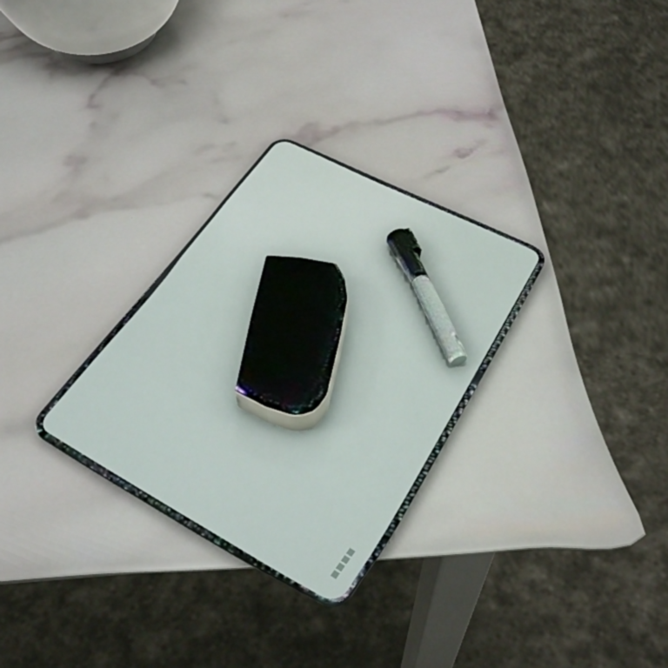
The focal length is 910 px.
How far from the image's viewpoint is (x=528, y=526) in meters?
0.52

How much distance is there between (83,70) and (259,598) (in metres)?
0.74

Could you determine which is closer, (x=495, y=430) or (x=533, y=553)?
(x=495, y=430)

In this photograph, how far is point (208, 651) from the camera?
117.1 cm

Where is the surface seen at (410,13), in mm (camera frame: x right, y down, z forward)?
(68, -282, 801)

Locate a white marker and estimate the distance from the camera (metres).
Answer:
(427, 297), 0.593 metres

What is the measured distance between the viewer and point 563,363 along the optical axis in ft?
1.92

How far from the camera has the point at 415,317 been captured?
0.60 meters

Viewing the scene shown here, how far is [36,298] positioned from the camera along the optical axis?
61.5cm

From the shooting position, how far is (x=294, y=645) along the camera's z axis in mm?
1176

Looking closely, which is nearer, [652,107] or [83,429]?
[83,429]

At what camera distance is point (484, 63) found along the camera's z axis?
760mm

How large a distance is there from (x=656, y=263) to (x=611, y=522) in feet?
3.70

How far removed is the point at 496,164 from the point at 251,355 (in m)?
0.26

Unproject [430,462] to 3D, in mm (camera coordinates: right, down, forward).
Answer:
(57, 76, 537)

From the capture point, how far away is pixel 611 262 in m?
1.55

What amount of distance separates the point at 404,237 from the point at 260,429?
0.17 meters

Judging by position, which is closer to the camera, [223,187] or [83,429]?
[83,429]
